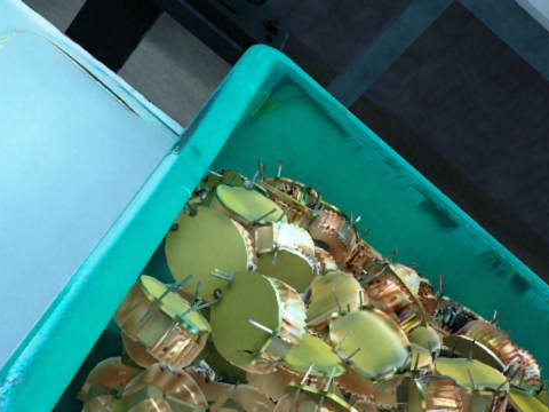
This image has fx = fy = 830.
A string stretched from pixel column 528, row 371 to the coil at column 268, row 316 would measure 181 millimetres.
Of pixel column 40, row 107 and pixel column 188, row 288, the camera is farther from pixel column 40, row 107.
The coil at column 268, row 316 has a depth from the camera of 254 millimetres.
The picture puts pixel column 196, row 124 at a depth of 318 millimetres.
In this image, the depth of pixel column 132, row 322 is roughly 248 millimetres.
